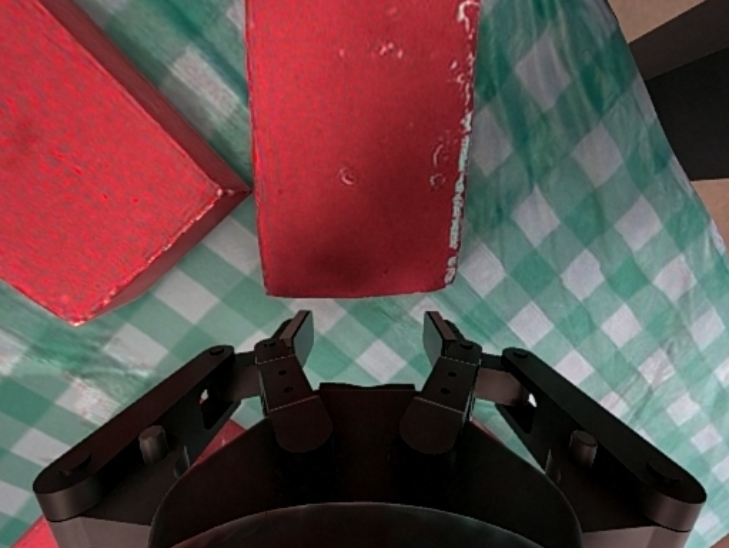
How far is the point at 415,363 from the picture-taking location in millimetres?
230

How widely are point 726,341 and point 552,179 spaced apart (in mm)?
266

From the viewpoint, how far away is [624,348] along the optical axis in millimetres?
251

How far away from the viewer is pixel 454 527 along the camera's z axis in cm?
2.5

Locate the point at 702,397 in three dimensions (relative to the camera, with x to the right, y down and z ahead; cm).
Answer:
(36.1, 13.2, 27.8)

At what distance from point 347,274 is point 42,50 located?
0.16m

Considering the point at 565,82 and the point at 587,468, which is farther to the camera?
the point at 565,82

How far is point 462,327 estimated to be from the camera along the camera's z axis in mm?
226

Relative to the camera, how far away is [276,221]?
0.14 meters

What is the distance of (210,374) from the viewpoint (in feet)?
0.30

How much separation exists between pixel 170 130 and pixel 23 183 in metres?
0.07

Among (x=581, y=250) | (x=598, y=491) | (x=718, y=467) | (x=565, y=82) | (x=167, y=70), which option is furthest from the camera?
(x=718, y=467)

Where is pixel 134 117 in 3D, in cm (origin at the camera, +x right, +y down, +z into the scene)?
(-10.5, -7.1, 12.7)

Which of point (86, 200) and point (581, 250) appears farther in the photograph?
point (581, 250)

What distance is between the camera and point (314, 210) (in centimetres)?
14.6

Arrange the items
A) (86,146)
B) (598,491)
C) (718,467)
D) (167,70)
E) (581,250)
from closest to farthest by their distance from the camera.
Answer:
(598,491)
(86,146)
(167,70)
(581,250)
(718,467)

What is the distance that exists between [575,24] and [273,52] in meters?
0.19

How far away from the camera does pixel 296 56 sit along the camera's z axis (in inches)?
5.11

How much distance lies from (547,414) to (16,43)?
0.806 ft

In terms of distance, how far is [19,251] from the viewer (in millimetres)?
135

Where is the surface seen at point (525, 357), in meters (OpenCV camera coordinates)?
(0.060, 0.031, 0.098)

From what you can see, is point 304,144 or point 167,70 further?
point 167,70

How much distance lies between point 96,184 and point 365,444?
169mm
